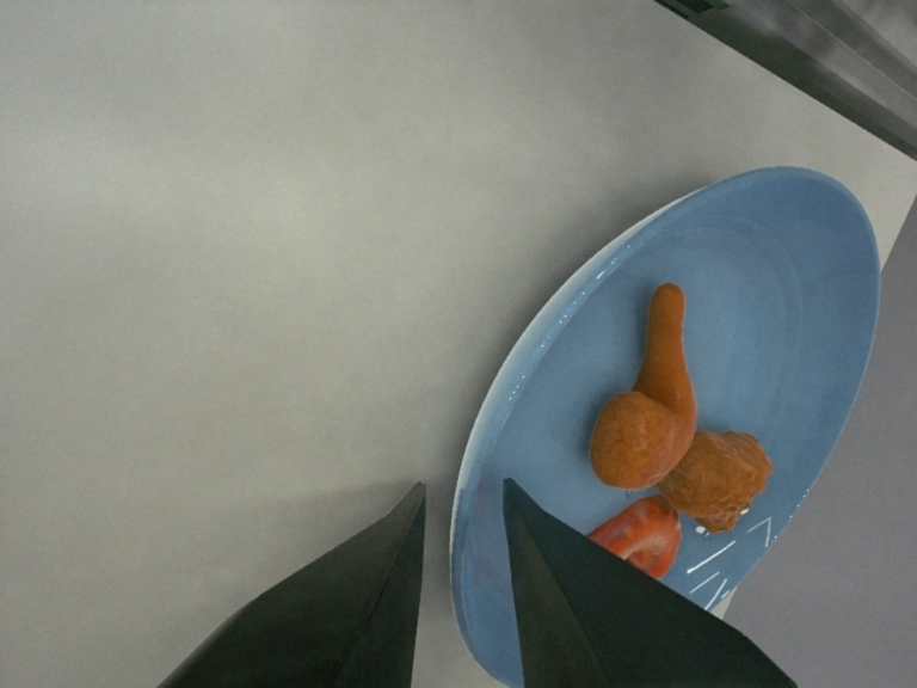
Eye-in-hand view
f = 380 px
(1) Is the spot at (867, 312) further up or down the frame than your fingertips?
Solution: Up.
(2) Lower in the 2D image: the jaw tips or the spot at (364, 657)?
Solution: The spot at (364, 657).
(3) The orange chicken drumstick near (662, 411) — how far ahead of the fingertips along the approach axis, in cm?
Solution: 0.6 centimetres.
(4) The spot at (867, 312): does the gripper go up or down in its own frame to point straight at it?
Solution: Up.
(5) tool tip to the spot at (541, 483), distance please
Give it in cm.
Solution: 3.8 centimetres.
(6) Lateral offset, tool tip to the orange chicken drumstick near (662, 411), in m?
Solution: Right 0.065 metres.
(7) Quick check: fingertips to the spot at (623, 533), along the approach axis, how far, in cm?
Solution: 4.9 centimetres.
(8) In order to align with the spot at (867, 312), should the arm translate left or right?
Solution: Right.
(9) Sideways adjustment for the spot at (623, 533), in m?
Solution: Right 0.069 metres.
